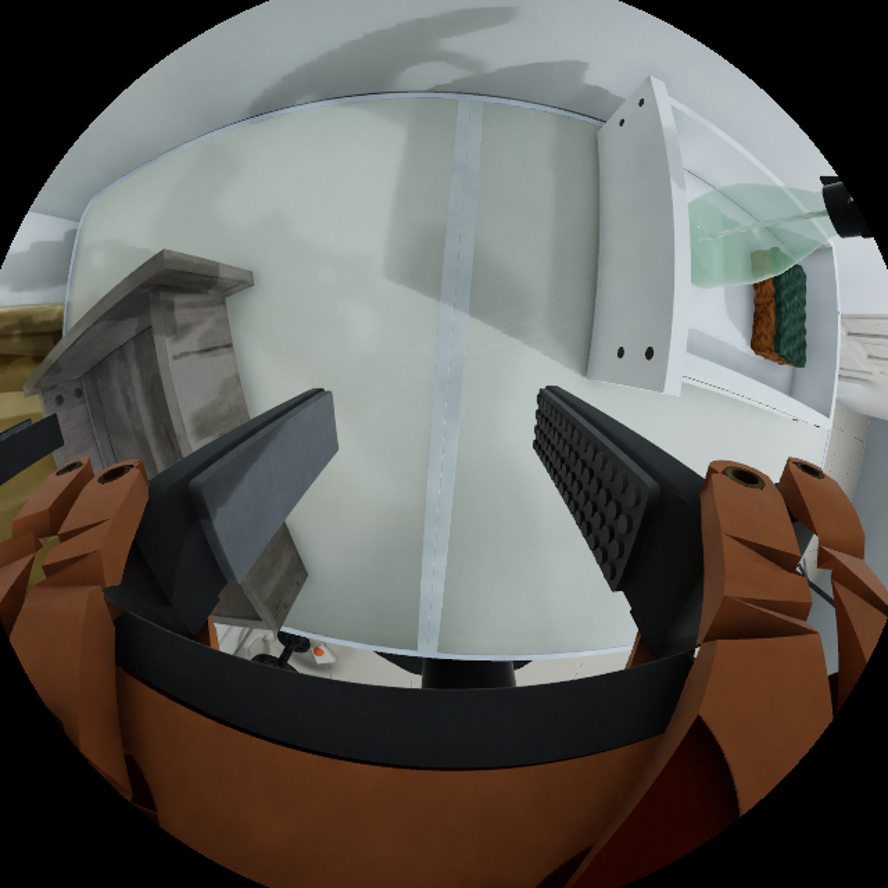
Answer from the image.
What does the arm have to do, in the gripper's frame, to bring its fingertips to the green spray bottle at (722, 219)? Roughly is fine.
Right by 7 inches, up by 5 inches and forward by 3 inches.
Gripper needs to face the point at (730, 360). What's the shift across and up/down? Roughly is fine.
Right by 11 inches and up by 1 inch.
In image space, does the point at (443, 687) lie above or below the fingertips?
In the image, the point at (443, 687) is below the fingertips.
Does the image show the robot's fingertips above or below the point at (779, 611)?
The robot's fingertips appear above the point at (779, 611) in the image.
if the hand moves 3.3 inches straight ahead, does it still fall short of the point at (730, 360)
Yes.
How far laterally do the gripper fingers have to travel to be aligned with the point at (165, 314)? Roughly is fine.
Left by 7 inches.
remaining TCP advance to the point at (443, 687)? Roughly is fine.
~5 inches.
